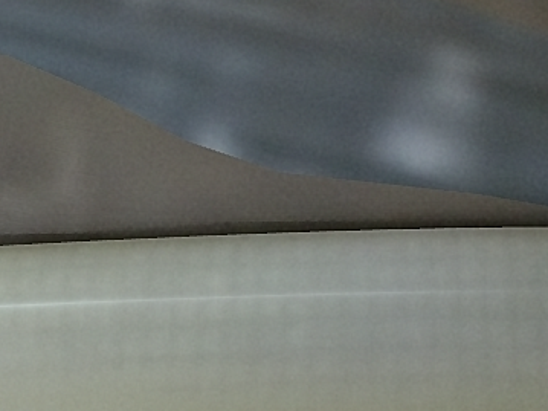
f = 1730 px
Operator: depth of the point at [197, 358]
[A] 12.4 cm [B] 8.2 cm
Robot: B
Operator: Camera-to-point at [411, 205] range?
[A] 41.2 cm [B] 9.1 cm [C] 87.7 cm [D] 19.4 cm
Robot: B
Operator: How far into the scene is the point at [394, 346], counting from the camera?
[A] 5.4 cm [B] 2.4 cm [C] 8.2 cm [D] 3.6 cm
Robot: C
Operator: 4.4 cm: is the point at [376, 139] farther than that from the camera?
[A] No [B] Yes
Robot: B
